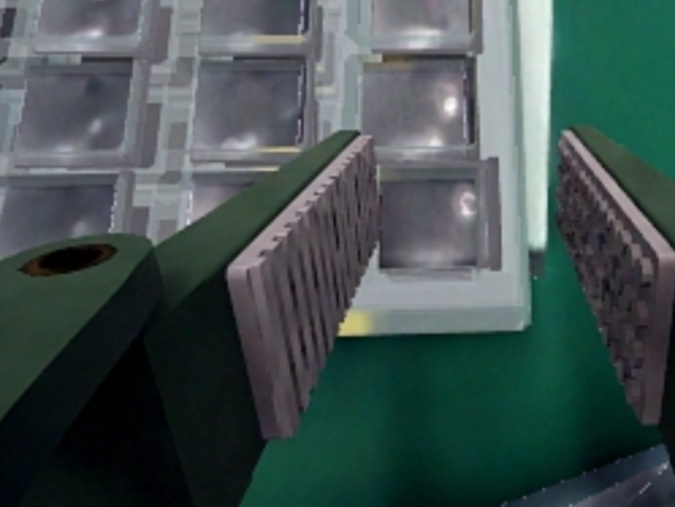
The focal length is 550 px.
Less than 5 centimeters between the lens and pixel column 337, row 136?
no
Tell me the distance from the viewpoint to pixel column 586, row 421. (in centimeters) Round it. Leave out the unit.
14
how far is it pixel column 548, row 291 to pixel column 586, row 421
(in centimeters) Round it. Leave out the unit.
4
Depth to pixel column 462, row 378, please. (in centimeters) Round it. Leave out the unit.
15
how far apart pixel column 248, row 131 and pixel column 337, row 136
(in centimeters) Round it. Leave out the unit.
3
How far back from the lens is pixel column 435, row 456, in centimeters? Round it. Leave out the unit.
15
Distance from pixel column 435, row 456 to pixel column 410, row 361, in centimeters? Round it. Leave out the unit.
3
